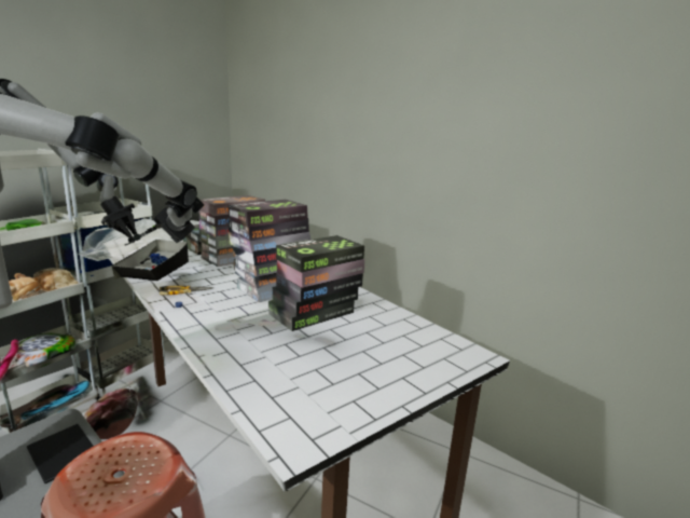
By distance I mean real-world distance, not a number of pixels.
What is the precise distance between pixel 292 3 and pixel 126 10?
2.439 feet

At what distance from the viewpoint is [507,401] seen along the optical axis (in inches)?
63.34

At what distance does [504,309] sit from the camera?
154.2 cm

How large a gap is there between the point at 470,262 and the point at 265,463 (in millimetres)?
1122

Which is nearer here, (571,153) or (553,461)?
(571,153)

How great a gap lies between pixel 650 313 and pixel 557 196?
0.419m

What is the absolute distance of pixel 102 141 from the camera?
32.60 inches

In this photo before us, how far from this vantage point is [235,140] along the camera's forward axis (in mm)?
2372

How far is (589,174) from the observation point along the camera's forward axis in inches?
50.55

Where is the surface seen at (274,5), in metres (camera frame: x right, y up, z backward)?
(-0.332, 1.183, -1.964)

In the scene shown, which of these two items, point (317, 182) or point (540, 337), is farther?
point (317, 182)

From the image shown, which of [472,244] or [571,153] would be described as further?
[472,244]

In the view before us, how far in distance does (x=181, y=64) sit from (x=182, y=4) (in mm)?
269

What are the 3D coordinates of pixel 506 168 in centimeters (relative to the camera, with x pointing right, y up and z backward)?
(53.3, 29.9, -143.5)

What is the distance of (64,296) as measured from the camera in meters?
1.546

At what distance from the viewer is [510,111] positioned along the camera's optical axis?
1.389m

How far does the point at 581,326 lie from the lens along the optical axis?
4.545ft

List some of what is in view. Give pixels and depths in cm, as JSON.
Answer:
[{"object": "dark toy box", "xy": [314, 257], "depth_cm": 107.7}]
